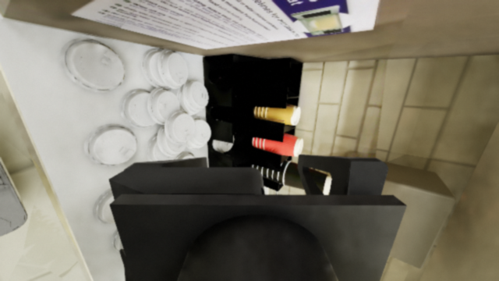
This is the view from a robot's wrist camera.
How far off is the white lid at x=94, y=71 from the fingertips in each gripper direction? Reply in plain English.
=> Move 10.1in to the left, 3.7in up and 5.7in forward.
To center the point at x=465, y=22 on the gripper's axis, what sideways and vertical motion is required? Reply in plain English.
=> Aligning the claw with the point at x=465, y=22 in the tool frame takes 9.3in to the right and 5.4in up.
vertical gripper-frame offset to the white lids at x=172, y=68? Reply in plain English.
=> 4.2in up in the wrist view.
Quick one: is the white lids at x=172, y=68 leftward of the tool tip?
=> Yep.
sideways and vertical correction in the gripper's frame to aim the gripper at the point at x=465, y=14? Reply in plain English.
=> To center the point at x=465, y=14 on the tool axis, the gripper moves 8.3in to the right and 5.4in up.
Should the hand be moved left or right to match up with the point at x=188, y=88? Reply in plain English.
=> Hmm, left.
